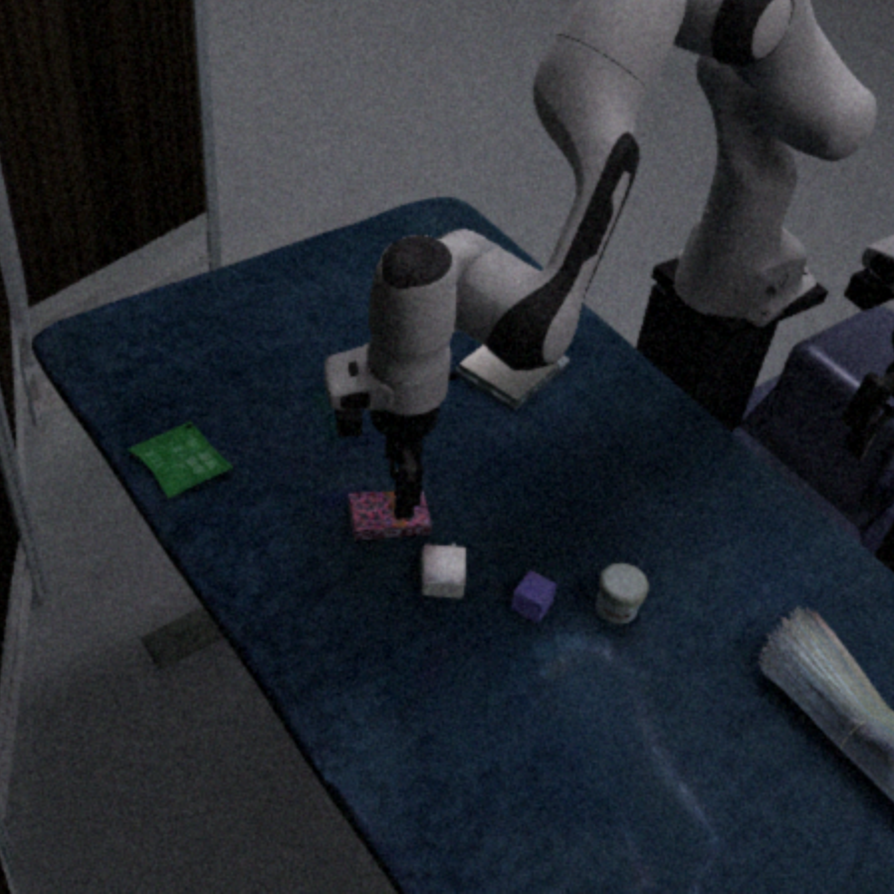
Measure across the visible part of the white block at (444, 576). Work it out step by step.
Actual span ≈ 6.0 cm
Opposite edges: (444, 546), (444, 597)
Span in the image = 597 - 546 = 51 px
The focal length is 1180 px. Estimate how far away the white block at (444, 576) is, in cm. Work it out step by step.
Distance = focal length × actual span / span in the image = 1180 × 6.0 / 51 = 138.8 cm
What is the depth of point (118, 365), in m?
1.578
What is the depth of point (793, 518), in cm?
148.5
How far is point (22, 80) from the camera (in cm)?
199.8
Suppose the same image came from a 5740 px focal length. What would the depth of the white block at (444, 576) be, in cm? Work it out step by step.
Distance = focal length × actual span / span in the image = 5740 × 6.0 / 51 = 675.3 cm
